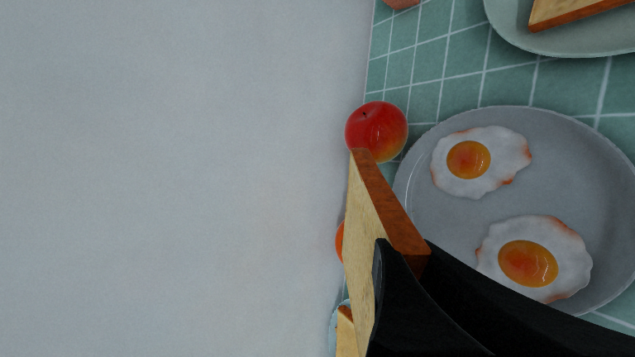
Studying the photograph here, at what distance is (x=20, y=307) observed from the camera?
0.174m

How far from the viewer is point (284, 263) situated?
31.0cm

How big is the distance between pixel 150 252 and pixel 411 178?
280mm

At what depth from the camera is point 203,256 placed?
24.8cm

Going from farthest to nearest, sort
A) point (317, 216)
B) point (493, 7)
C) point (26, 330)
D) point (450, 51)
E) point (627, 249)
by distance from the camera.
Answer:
1. point (317, 216)
2. point (450, 51)
3. point (493, 7)
4. point (26, 330)
5. point (627, 249)

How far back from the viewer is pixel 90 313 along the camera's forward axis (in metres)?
0.199

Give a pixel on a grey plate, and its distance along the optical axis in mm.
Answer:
(584, 160), 175 mm

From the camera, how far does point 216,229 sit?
0.252 metres

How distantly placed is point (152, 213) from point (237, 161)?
3.57 inches

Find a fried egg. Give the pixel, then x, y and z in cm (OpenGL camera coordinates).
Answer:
[481, 149], at (14.9, 2.7, -21.6)

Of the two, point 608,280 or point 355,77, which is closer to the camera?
point 608,280

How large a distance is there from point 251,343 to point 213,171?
221 millimetres

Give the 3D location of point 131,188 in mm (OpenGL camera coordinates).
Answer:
(-160, -8, -205)

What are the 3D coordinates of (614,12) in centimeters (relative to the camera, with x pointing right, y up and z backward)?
(20.7, 11.6, -16.6)

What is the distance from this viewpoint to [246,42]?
9.69 inches

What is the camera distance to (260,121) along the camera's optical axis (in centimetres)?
26.6

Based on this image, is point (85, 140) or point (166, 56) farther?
point (166, 56)

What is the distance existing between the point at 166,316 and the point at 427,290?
254 millimetres

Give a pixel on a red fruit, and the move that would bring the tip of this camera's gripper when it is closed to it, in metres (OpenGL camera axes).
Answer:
(372, 121), offset (0.020, 0.096, -0.140)

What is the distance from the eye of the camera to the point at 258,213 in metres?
0.279
